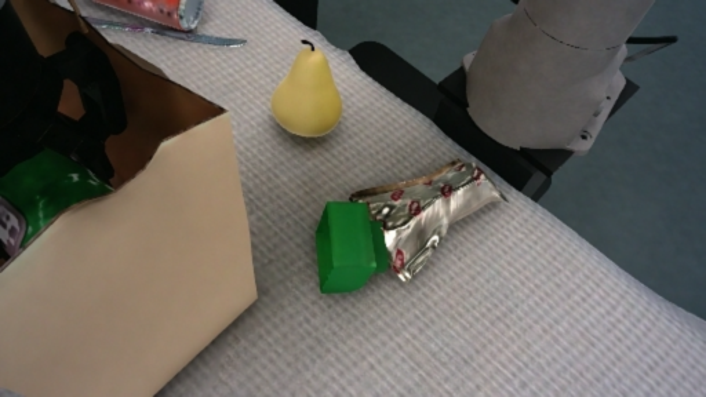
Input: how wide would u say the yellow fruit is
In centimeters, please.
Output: Approx. 6.6cm
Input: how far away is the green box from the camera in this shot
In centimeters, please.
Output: Approx. 43.5cm
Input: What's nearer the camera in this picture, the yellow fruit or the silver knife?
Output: The yellow fruit
